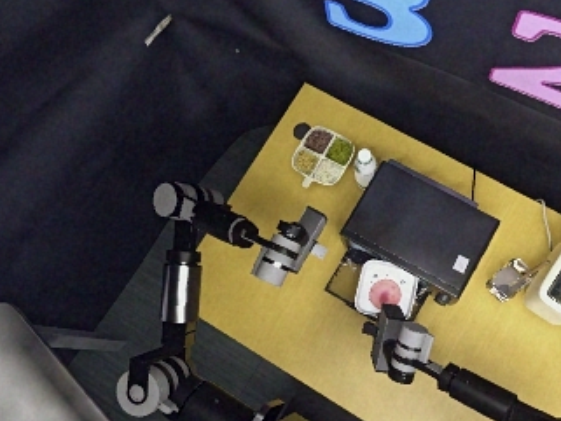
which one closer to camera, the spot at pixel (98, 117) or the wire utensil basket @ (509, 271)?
The wire utensil basket @ (509, 271).
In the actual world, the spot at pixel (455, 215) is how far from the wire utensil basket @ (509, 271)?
0.28 m.
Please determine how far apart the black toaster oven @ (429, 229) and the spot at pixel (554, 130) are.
0.44 m.
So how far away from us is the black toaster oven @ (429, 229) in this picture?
1.32 m.
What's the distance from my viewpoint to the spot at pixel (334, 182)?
1.60 m.
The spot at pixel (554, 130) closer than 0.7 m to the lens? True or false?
False.
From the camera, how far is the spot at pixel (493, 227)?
1.29 m.
